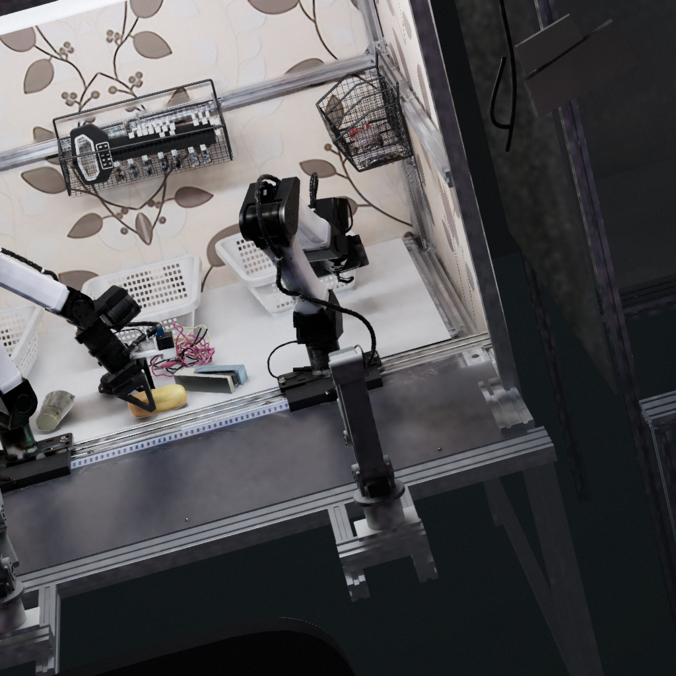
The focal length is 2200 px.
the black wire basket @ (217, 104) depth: 474 cm
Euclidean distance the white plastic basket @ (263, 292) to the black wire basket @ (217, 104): 45 cm
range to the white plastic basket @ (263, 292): 459 cm
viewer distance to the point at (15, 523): 395 cm
